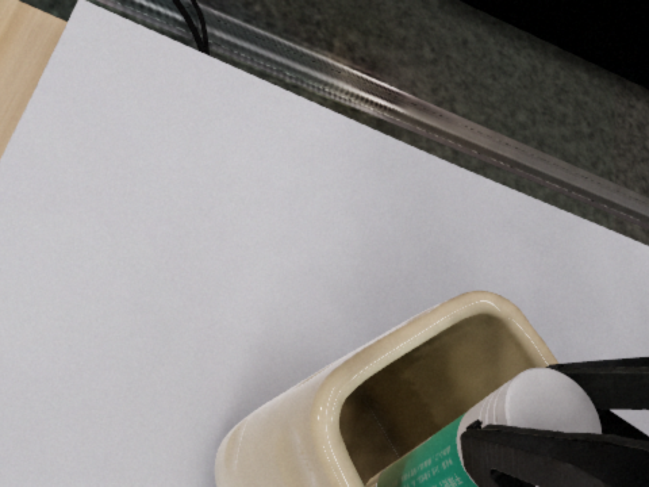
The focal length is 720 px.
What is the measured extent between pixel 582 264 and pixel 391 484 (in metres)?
0.214

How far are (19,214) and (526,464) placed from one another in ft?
0.698

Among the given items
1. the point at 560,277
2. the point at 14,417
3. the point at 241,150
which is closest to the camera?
the point at 14,417

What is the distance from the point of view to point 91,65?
0.313m

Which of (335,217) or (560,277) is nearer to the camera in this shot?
(335,217)

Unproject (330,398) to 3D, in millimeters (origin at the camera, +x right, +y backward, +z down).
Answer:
(2, -182, 39)

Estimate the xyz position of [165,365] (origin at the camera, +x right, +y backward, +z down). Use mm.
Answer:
(-60, -278, 47)

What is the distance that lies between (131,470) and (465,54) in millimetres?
1224

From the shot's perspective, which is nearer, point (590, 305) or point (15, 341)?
point (15, 341)

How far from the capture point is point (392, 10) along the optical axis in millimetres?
1325

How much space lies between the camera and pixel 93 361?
26.9 centimetres

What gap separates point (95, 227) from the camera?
0.944ft

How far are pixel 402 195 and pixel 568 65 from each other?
1.243 metres

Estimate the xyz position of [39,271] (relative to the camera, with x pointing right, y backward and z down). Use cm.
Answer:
(-10.6, -27.3, 1.0)

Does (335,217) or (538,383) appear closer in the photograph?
(538,383)

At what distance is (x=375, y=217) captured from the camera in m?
0.343

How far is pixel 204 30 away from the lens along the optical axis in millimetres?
1088

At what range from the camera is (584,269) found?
1.256 ft

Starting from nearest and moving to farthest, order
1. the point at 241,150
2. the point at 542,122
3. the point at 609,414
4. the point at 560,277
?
the point at 609,414, the point at 241,150, the point at 560,277, the point at 542,122

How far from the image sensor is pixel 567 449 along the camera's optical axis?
0.450ft

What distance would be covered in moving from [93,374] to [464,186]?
20.4cm

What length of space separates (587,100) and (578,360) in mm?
1203

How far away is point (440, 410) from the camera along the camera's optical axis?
10.45 inches
